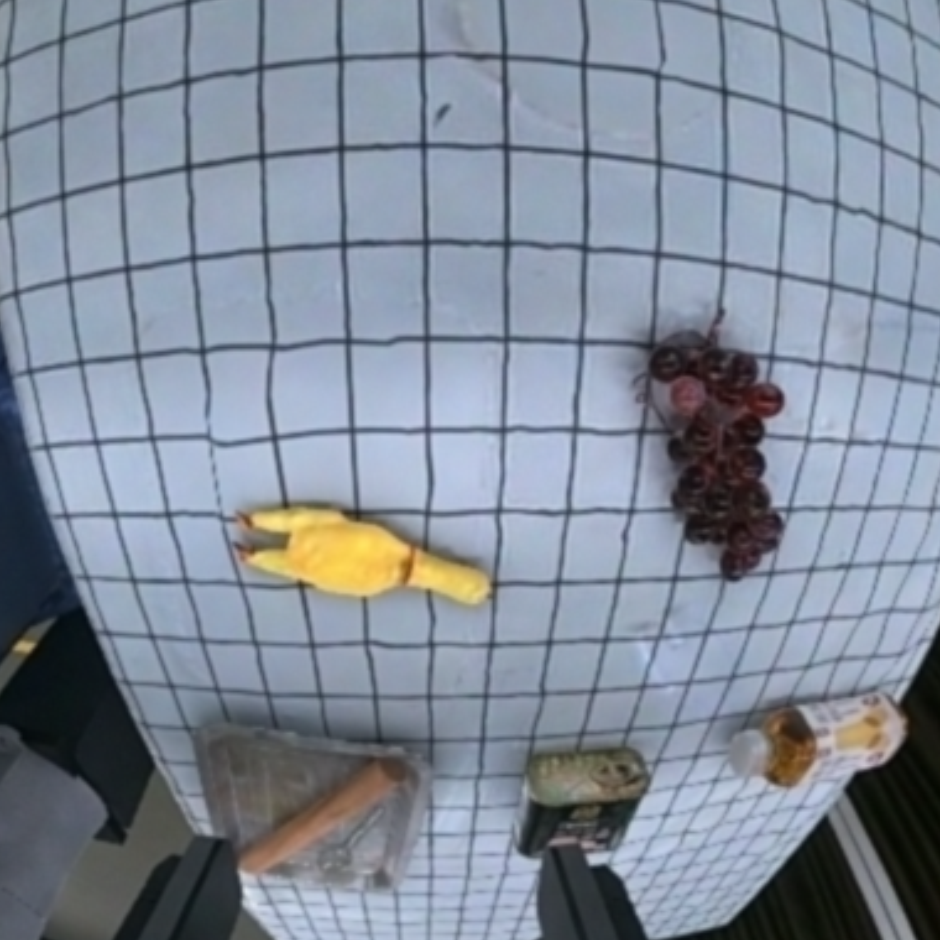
Q1. Operator question: how far should I jog the arm left/right and up/down to center on the yellow rubber chicken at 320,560? Answer in centimeters.
A1. left by 4.3, up by 2.5

Q2. Operator check: the black meat can left or right of TCP?
A2. right

Q3. How far must the arm move sideways so the gripper is aligned with the spot at 275,859? Answer in centimeters.
A3. left by 12.3

Q4. So is the juice bottle at 800,735 left of the fingers, or right of them?
A4. right

Q5. Given the gripper's current pointing direction, how far ahead of the fingertips is the yellow rubber chicken? Answer in centimeters.
A5. 18.8

Q6. Is the gap between the fingertips and the spot at 377,575 smaller than 40 cm?
A6. Yes

